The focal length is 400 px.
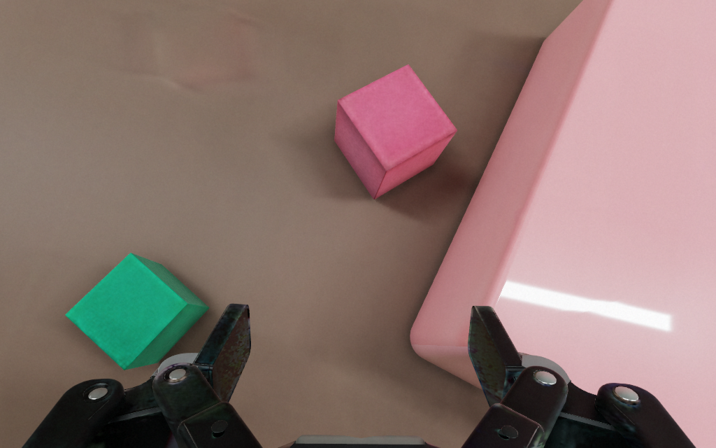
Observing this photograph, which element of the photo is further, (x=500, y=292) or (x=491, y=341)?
(x=500, y=292)

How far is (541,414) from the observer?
0.096 meters

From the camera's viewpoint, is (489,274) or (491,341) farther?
(489,274)

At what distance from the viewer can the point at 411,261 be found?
1.020 feet

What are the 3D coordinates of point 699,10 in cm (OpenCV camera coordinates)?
(22.7, -14.2, 26.6)

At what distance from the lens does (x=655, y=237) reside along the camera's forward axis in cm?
22.0

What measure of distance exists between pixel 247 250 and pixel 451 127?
17.3 centimetres

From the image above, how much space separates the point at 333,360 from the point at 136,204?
0.187 metres

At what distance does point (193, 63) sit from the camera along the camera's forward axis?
33.5cm

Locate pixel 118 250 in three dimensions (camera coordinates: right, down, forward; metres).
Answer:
(-0.175, 0.019, 0.291)

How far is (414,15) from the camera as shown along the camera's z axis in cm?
37.0

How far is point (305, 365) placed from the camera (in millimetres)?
284

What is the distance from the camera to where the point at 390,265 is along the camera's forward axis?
0.308m

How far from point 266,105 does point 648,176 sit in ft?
0.898

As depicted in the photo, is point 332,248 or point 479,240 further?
point 332,248

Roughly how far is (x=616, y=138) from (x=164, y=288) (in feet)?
0.925

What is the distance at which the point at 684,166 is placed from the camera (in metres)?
0.234
